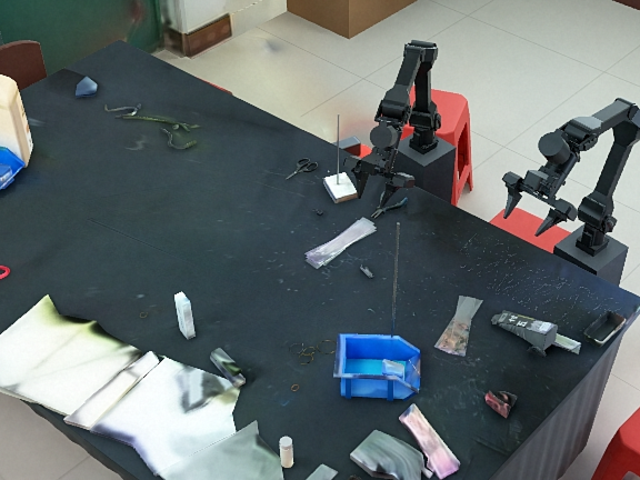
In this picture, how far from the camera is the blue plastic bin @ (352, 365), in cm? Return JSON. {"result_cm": 237}
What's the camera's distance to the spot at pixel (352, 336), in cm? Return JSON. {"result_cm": 234}
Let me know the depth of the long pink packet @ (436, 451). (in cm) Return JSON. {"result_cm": 219}
